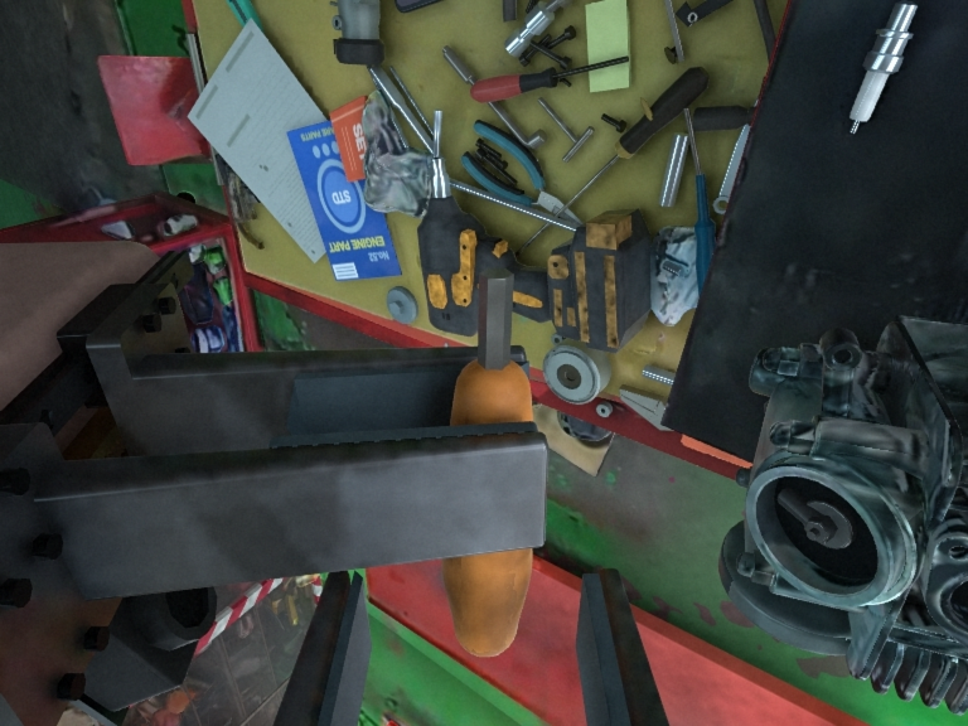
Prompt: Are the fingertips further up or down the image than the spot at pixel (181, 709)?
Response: Up.

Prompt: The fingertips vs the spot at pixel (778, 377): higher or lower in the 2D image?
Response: Lower.

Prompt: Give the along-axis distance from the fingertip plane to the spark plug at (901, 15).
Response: 10.5in.

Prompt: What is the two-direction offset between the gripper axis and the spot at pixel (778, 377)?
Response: Right 5.2in and down 1.3in.

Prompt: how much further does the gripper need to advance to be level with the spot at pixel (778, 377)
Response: 5.9in.

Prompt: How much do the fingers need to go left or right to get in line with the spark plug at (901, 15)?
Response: Right 8.3in.

